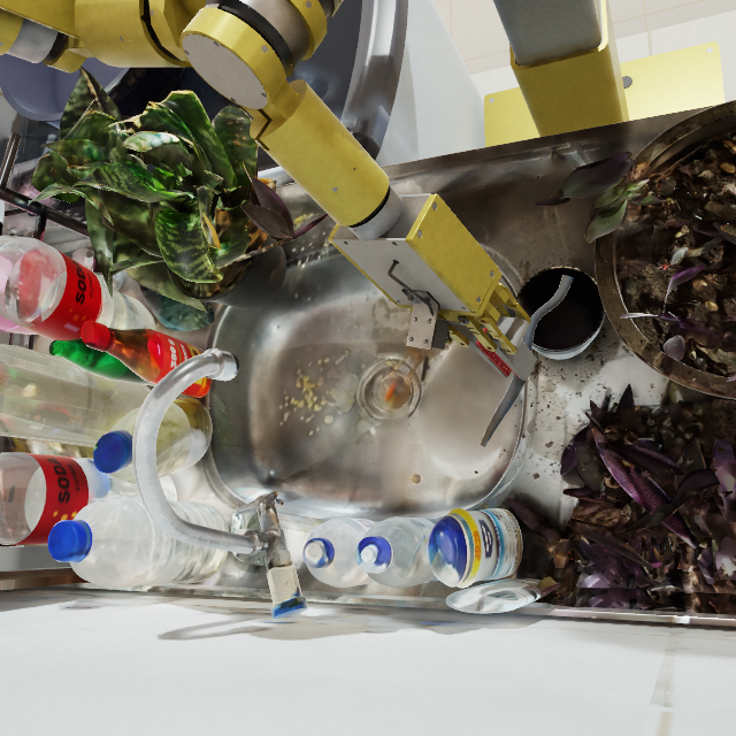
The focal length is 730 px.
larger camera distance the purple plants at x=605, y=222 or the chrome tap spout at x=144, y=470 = the purple plants
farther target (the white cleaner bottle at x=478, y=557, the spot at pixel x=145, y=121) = the spot at pixel x=145, y=121
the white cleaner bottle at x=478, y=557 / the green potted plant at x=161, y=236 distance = 47.7cm
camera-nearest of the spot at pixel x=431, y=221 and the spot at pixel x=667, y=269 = the spot at pixel x=431, y=221
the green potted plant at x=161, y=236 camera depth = 79.6cm
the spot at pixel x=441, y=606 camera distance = 75.9cm
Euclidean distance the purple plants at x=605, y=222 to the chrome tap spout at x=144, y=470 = 44.5cm
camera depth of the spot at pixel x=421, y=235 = 48.8cm
